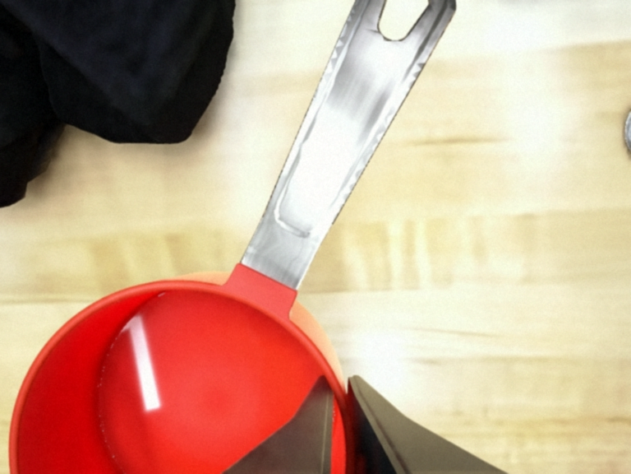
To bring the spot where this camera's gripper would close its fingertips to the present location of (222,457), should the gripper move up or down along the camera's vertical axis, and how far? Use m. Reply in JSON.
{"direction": "down", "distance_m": 0.024}

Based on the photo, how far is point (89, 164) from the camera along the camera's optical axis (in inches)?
7.25

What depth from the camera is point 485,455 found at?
0.626ft

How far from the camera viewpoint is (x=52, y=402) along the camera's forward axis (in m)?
0.115

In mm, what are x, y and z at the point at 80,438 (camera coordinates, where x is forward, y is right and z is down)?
(127, -60, 52)

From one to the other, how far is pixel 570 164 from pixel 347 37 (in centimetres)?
9.8

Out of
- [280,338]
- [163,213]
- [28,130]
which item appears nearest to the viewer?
[280,338]

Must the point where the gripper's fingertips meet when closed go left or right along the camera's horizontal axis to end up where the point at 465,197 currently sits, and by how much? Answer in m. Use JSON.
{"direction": "right", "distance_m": 0.046}

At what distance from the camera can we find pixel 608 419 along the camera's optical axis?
7.14 inches

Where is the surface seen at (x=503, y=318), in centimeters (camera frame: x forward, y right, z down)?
(17.8, 6.8, 3.0)

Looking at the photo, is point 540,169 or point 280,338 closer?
point 280,338

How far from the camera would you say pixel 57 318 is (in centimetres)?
20.1

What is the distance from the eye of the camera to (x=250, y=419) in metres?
0.135

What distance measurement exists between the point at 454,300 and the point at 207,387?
9.3 cm

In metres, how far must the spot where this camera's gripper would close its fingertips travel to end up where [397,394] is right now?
0.078

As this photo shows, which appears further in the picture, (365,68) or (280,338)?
(280,338)

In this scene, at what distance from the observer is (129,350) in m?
0.135

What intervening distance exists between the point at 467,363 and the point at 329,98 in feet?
0.401

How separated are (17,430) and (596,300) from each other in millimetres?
176

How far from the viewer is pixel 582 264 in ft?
0.559

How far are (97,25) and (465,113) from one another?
112mm

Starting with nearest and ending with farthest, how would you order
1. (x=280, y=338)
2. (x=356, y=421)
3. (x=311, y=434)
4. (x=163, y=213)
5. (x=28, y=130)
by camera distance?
(x=311, y=434) → (x=356, y=421) → (x=280, y=338) → (x=28, y=130) → (x=163, y=213)

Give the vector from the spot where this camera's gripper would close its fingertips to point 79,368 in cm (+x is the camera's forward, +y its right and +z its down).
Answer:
(0.3, -6.5, -0.4)

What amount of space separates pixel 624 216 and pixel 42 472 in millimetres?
184

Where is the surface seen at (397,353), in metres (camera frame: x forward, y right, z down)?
(0.186, 0.031, 0.044)

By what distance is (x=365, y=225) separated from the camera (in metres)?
0.177

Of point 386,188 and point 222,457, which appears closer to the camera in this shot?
point 222,457
